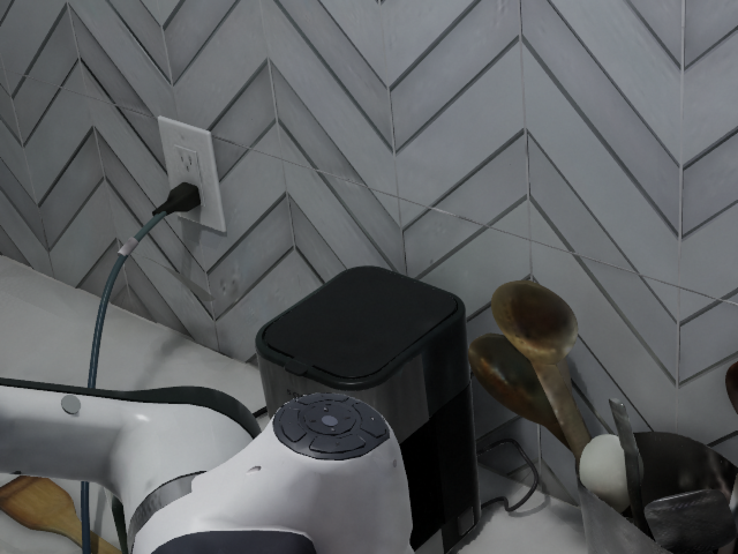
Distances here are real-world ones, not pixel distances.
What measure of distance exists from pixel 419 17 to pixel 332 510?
0.545 meters

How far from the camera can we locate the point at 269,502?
0.893 m

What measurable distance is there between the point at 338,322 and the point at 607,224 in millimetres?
248

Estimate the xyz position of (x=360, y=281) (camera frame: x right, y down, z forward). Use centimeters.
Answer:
(-0.8, 0.4, 138.0)

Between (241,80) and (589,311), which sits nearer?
(589,311)

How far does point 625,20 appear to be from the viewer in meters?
1.162

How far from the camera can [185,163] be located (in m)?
1.609

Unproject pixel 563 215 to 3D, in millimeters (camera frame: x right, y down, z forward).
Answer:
(167, -53, 1302)

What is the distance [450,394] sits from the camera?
1348 millimetres

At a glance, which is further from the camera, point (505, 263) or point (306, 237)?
point (306, 237)

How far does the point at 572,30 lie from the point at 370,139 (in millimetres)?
275

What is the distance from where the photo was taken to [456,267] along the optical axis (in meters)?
1.420

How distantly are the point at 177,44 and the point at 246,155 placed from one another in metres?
0.132

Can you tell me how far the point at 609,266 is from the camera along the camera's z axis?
4.250 ft

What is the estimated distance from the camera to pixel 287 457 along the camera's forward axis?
0.888 m

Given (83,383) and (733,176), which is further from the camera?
(83,383)

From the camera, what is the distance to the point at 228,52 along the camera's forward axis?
1.487 metres
